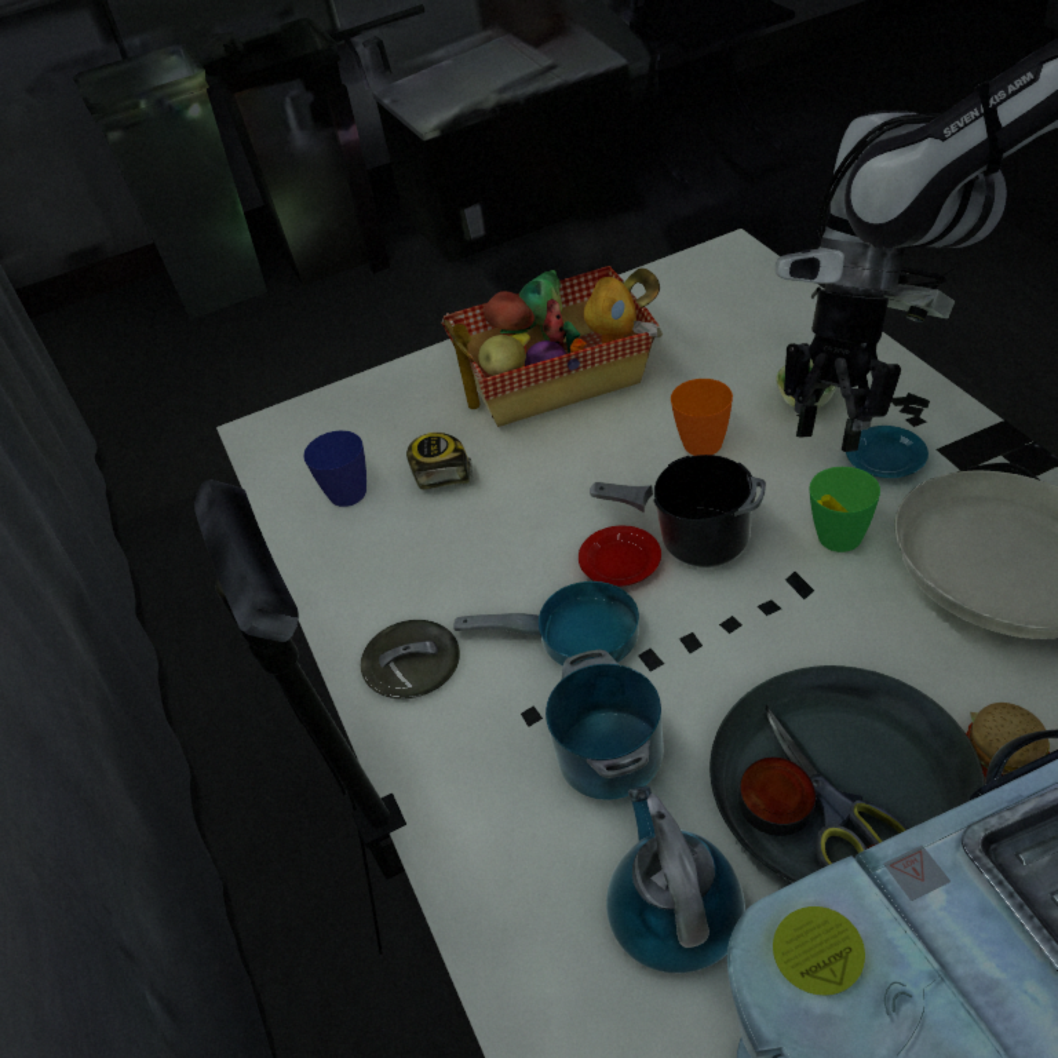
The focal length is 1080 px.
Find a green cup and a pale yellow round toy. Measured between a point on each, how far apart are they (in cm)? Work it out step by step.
Green cup: pixel (831, 522), depth ≈ 122.1 cm
Pale yellow round toy: pixel (492, 356), depth ≈ 142.0 cm
Difference in the image plane ≈ 44.7 cm
Depth difference = 142.0 - 122.1 = 19.9 cm
Total distance = √(difference in the image plane² + depth difference²) = √(44.7² + 19.9²) = 48.9 cm
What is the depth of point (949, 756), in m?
1.047
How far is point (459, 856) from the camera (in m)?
1.053
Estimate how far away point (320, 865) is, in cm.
192.3
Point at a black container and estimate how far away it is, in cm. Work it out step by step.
Location: (721, 498)
Opposite edges: (685, 563), (720, 456)
Apparent size = √((720 - 685)² + (563 - 456)²) = 113 px
True size ≈ 13.5 cm
Distance = focal length · true size / apparent size = 1080 · 13.5 / 113 = 129.0 cm
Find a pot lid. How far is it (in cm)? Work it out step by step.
Location: (398, 668)
Opposite edges: (360, 659), (459, 659)
Apparent size = 459 - 360 = 99 px
True size ≈ 11.5 cm
Distance = focal length · true size / apparent size = 1080 · 11.5 / 99 = 125.5 cm
